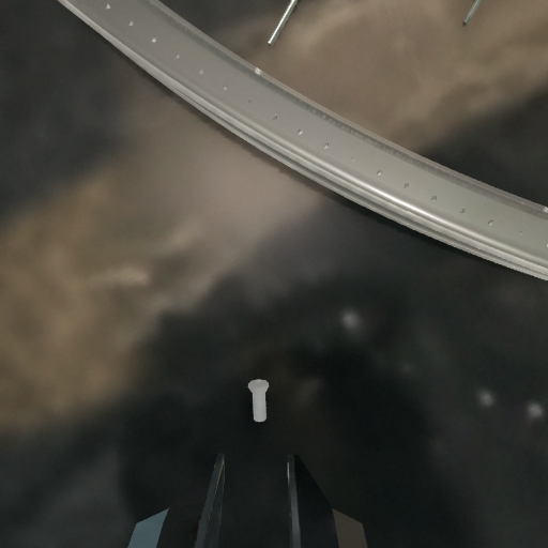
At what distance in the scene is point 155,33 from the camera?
9.8 cm

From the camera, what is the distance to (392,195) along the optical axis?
0.095m

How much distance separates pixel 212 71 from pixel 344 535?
0.274 ft

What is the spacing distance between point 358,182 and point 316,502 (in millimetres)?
61

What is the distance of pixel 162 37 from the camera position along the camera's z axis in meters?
0.098

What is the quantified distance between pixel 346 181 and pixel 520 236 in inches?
1.20

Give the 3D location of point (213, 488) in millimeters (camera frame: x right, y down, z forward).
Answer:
(-12, 43, 112)

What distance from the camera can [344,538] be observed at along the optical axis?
95 mm

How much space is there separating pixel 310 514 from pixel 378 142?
0.221ft

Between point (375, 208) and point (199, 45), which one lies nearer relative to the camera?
point (199, 45)

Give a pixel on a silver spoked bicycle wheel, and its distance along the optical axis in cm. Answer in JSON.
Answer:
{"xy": [209, 65], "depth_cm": 9.7}

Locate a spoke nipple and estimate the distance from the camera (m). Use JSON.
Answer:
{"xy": [259, 395], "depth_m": 0.164}

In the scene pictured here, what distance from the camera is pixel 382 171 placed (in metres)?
0.095

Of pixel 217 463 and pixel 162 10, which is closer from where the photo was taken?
pixel 162 10

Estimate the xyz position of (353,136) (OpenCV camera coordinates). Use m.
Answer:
(0.014, -0.024, 0.095)

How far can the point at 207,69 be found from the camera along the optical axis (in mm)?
97

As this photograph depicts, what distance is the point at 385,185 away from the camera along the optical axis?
0.095 m

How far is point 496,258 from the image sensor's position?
12.0cm
